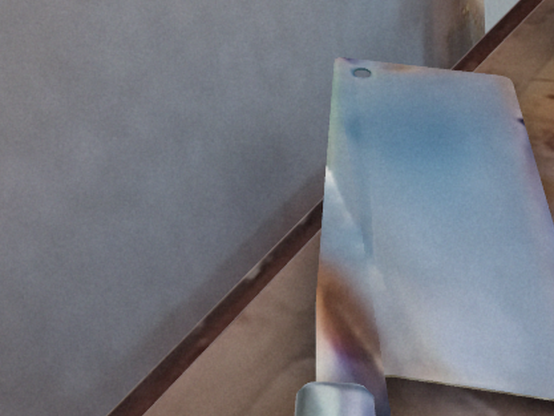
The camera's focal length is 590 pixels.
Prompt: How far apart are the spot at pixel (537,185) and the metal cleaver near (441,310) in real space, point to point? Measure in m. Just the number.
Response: 0.080

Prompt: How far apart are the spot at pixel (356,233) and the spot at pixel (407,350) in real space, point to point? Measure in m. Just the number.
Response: 0.049

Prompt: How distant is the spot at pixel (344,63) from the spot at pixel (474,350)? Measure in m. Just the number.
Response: 0.165

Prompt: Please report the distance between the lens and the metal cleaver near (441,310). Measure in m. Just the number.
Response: 0.196

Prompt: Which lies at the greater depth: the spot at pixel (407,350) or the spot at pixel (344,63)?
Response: spot at pixel (344,63)

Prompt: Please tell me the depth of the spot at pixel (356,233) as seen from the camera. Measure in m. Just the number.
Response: 0.218

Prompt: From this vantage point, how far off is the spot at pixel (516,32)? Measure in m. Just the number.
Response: 0.334

